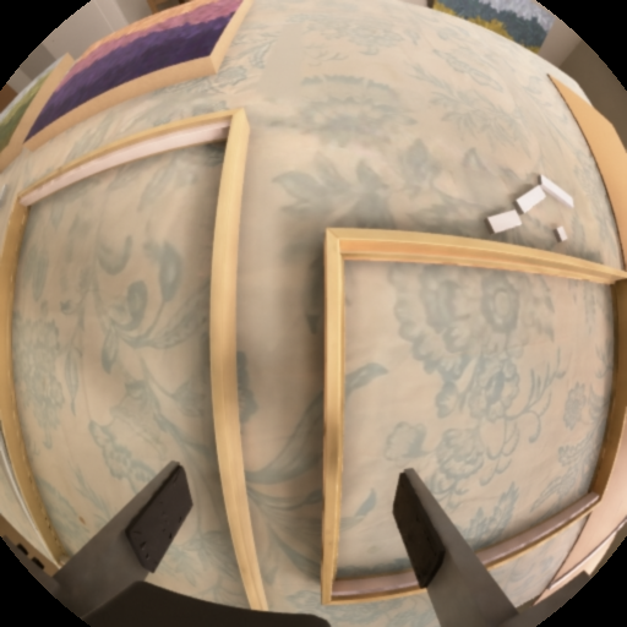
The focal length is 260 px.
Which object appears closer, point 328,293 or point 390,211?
point 328,293

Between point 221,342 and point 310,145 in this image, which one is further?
point 310,145

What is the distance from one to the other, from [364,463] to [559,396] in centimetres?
14.9

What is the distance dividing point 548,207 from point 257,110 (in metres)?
0.23

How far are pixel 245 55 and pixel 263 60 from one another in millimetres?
23

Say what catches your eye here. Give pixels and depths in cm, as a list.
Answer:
- purple painting (176,52): 12.7 cm
- white block (503,222): 12.8 cm

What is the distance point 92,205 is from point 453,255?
0.24m

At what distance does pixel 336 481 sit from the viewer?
0.10 metres

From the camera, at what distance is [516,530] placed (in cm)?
11.4

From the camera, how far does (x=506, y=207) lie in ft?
0.44

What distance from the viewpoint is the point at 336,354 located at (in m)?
0.11

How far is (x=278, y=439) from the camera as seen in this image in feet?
0.41

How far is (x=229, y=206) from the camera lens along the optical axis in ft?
0.37

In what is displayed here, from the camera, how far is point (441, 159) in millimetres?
137

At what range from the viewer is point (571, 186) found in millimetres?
138

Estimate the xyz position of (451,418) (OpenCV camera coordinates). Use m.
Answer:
(0.076, 0.057, 0.124)

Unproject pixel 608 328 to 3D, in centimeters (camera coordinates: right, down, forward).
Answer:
(25.8, 1.3, 12.7)
